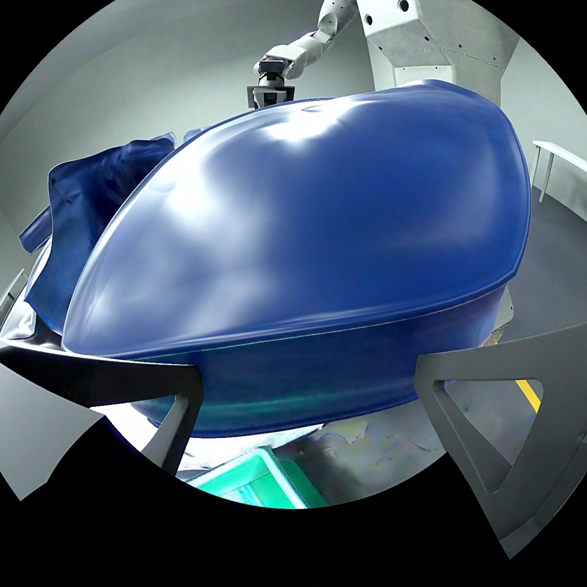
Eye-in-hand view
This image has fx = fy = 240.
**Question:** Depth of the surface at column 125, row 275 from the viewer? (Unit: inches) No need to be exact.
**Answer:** Approx. 4 inches.

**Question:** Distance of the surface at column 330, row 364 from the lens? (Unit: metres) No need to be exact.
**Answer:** Approx. 0.09 metres.

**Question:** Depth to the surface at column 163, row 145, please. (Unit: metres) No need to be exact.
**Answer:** Approx. 0.34 metres.

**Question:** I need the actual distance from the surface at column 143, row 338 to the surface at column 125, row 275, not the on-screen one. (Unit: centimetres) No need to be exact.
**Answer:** Approx. 5 centimetres.

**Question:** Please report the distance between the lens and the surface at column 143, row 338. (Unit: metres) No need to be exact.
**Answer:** Approx. 0.08 metres.

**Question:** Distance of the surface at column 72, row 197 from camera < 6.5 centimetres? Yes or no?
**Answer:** No.

